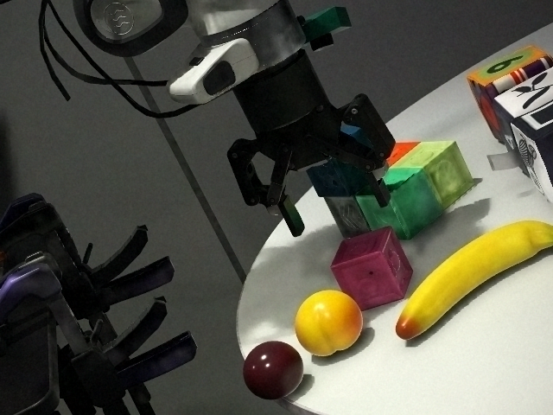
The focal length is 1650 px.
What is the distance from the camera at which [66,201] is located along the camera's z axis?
8.510 ft

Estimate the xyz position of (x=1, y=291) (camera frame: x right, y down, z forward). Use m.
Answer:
(-0.248, 0.076, 1.487)

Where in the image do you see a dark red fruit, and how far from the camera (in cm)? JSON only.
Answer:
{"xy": [272, 380], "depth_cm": 144.2}

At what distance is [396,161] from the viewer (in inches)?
67.62

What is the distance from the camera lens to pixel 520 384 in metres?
1.295

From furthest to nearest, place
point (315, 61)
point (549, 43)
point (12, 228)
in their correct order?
point (315, 61) > point (549, 43) > point (12, 228)

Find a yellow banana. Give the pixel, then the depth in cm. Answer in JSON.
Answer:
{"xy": [460, 275], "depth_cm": 146.4}

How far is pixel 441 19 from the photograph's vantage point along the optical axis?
2.606 meters

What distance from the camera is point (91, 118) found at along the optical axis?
2.563 meters

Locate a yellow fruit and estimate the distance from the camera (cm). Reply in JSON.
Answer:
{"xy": [329, 319], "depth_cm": 146.9}

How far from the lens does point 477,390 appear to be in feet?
4.323

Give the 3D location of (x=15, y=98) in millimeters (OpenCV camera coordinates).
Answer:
(-402, -167, 2537)

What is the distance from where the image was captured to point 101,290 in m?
1.723

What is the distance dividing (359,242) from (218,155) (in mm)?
1060

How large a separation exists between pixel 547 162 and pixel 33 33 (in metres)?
1.185

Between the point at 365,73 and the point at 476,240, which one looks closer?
the point at 476,240

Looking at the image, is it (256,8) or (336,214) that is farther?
(336,214)

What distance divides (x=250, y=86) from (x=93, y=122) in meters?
1.131

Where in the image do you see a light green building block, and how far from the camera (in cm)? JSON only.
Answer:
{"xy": [444, 166], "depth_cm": 168.6}

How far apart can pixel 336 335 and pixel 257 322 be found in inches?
7.49

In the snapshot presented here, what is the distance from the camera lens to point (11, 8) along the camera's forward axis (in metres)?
2.498
